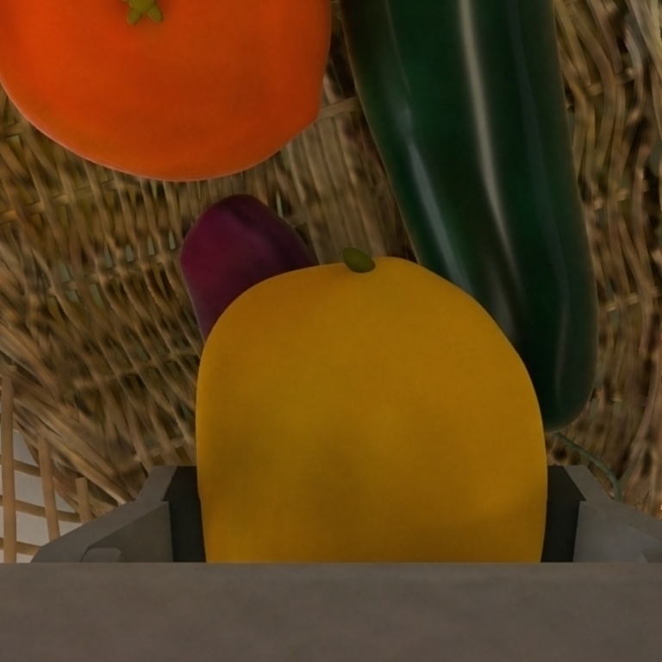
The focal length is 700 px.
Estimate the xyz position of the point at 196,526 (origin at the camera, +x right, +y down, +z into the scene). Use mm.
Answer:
(-26, 37, 133)

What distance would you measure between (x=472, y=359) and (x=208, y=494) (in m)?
0.053

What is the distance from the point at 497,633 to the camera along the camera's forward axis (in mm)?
84

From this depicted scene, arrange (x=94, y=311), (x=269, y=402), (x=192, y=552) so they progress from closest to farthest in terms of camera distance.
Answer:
(x=269, y=402)
(x=192, y=552)
(x=94, y=311)

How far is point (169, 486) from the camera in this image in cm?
13.7

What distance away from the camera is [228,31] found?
0.434 feet

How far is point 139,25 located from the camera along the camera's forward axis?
5.17 inches

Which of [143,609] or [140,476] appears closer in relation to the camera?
[143,609]

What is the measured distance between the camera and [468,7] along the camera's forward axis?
0.449 ft

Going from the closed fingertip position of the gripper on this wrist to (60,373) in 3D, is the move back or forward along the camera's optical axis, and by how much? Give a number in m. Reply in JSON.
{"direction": "forward", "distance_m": 0.044}

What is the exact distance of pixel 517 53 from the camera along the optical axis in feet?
0.464

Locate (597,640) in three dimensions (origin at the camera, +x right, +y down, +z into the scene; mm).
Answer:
(32, 37, 83)

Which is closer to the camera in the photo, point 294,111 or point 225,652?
point 225,652

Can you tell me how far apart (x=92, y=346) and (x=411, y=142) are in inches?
4.16

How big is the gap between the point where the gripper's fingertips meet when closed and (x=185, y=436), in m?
0.074

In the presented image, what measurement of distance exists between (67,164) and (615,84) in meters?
0.144

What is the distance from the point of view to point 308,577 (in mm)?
95

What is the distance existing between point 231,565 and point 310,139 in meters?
0.122

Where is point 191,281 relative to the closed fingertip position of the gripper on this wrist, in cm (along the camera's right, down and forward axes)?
(-4.2, -4.7, 1.8)

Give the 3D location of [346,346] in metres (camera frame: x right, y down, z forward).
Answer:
(0.003, 0.003, 0.112)

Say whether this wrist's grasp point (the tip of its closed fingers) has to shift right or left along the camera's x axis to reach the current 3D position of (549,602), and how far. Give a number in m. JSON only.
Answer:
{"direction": "right", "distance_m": 0.020}

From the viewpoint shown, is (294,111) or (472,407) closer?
(472,407)

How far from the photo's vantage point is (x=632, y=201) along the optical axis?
18.1 centimetres

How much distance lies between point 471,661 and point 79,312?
0.151 m

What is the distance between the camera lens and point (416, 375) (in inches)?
4.37

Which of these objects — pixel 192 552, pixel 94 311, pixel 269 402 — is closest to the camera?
pixel 269 402

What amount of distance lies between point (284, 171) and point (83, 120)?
0.062 m
